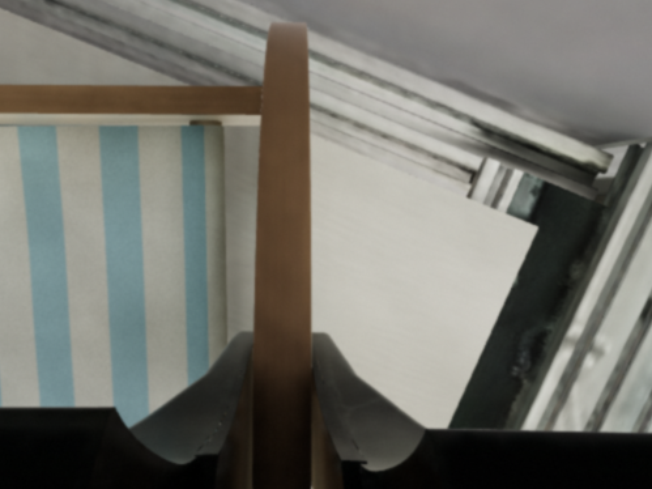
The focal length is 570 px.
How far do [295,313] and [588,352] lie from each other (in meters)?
0.33

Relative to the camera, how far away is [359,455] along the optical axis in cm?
6.6

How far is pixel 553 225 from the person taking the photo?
38.7 centimetres

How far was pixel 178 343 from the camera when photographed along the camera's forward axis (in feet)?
0.88

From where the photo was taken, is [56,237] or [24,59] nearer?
[56,237]

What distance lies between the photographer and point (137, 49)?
0.36 m

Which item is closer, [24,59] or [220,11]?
[24,59]

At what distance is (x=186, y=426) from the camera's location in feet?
0.26

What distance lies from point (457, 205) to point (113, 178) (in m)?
0.21

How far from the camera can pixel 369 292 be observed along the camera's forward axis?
14.65 inches

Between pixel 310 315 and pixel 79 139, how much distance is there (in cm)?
19.4

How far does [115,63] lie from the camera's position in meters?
0.35

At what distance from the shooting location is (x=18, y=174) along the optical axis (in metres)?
0.26

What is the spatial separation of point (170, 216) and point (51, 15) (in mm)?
192

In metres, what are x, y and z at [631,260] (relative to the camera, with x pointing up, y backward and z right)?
(-0.011, -0.378, 0.197)

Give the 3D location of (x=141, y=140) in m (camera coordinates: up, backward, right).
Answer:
(0.048, -0.259, -0.085)

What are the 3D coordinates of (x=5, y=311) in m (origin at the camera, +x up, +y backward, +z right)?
(-0.033, -0.272, -0.159)

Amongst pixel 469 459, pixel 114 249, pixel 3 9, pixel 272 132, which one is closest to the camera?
pixel 469 459

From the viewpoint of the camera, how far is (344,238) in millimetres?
368

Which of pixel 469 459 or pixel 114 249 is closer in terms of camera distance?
pixel 469 459

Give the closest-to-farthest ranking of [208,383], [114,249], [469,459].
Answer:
[469,459]
[208,383]
[114,249]

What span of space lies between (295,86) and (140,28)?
0.26 meters

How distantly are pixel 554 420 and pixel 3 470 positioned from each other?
40.8 cm
